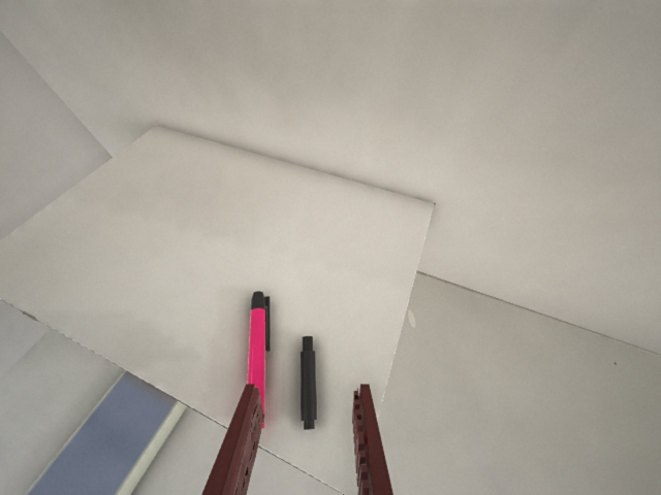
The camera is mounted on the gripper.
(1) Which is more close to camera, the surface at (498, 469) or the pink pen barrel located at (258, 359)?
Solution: Looks like the pink pen barrel located at (258, 359).
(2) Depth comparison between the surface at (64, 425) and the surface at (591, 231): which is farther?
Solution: The surface at (64, 425) sits farther back.
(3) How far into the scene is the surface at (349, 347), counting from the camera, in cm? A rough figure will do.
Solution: The depth is 16cm.
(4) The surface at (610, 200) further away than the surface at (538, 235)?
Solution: Nope.
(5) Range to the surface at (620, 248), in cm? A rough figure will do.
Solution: Maybe 19cm.
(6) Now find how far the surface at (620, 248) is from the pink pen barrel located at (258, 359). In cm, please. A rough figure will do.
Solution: It's about 28cm.
